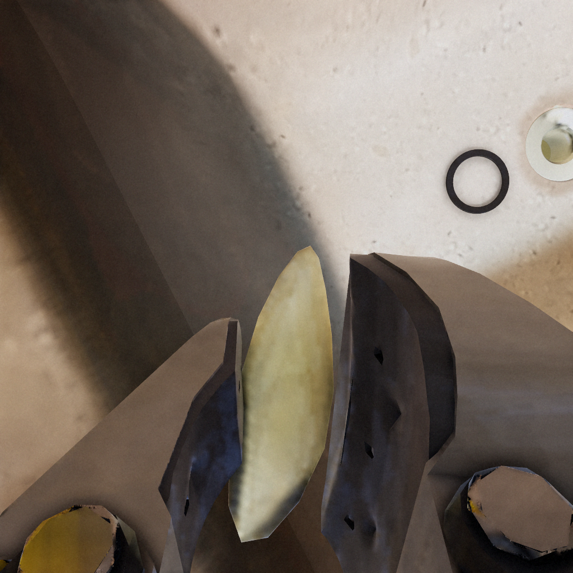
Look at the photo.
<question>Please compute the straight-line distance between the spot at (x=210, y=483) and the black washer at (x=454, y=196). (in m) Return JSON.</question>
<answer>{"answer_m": 0.338}</answer>
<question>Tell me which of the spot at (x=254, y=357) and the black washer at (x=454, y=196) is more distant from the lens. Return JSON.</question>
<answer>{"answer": "black washer at (x=454, y=196)"}</answer>
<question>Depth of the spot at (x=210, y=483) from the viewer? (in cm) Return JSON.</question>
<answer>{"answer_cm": 6.9}</answer>
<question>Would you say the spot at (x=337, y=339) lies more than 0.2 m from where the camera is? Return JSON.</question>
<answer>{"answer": true}</answer>
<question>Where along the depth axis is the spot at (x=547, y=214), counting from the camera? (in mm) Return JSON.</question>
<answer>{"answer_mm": 365}</answer>
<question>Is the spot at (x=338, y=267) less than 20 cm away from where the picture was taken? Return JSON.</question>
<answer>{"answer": false}</answer>
